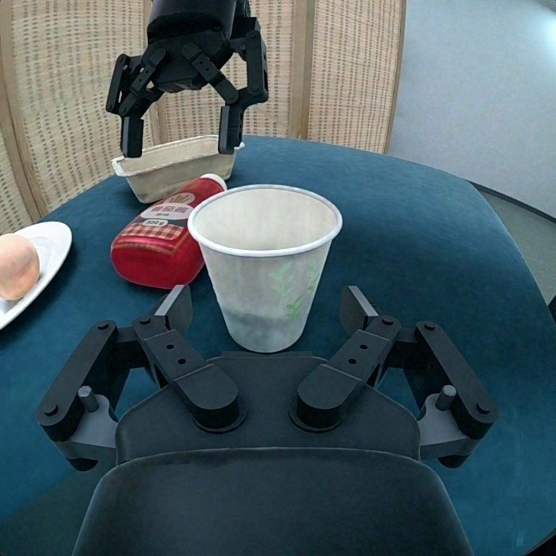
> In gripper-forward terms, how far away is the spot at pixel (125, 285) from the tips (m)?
About 0.054 meters, forward only.
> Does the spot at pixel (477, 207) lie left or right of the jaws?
Right, as far as I can tell.
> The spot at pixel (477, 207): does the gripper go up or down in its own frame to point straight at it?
In the gripper's own frame, pointing straight at the spot at pixel (477, 207) requires the gripper to move up.
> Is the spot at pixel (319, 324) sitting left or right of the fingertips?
Right, that's it.
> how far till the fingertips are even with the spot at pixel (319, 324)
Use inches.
The spot at pixel (319, 324) is 0.6 inches ahead.
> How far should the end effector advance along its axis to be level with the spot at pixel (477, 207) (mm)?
Estimated 237 millimeters.
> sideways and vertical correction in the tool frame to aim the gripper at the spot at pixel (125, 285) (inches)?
Go 4.8 inches to the left and 0.6 inches down.
